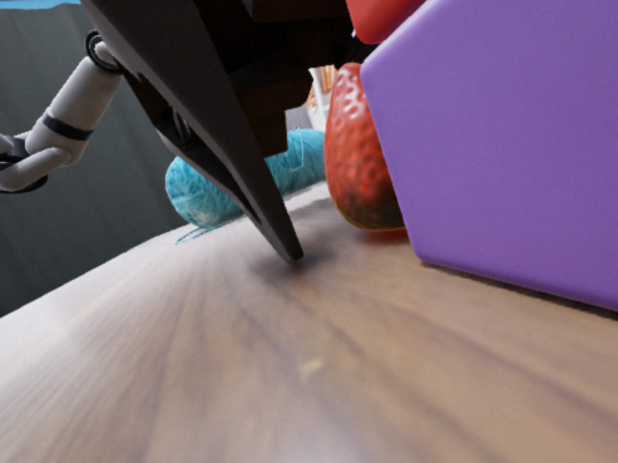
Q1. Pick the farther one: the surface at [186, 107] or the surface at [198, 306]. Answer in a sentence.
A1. Comparing the surface at [186, 107] with the surface at [198, 306], the object at greater depth is the surface at [198, 306].

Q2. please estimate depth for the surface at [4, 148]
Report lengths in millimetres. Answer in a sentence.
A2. The scene depth at the surface at [4, 148] is 435mm.

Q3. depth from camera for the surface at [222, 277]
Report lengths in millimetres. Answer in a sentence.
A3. The distance between the lens and the surface at [222, 277] is 96mm.

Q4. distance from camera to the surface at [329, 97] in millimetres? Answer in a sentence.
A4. Relative to the camera, the surface at [329, 97] sits at a depth of 839mm.

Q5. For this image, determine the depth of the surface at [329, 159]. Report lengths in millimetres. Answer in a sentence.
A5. Looking through the camera, the surface at [329, 159] is about 67mm away.

